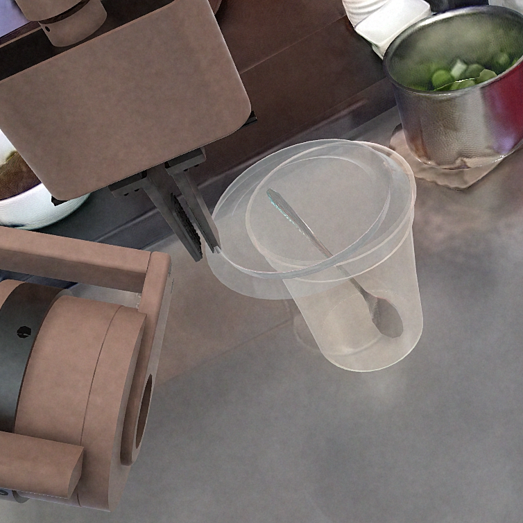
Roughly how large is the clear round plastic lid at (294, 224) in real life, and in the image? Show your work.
Actual size: about 15.7 cm
Edge pixels: (210, 267), (403, 170)
Apparent size = sqrt((403 - 210)^2 + (267 - 170)^2) = 216 px
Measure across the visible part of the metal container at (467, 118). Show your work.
Actual size: about 21.1 cm
Edge pixels: (457, 7), (461, 189)
Apparent size = sqrt((461 - 457)^2 + (189 - 7)^2) = 182 px
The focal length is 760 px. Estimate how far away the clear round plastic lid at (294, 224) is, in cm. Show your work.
Distance = focal length * actual size / apparent size = 760 * 15.7 / 216 = 55.2 cm
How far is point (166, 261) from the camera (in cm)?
25.0
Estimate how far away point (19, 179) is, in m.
0.992
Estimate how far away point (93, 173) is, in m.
0.493
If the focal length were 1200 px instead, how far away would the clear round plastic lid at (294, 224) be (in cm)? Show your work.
Distance = focal length * actual size / apparent size = 1200 * 15.7 / 216 = 87.2 cm
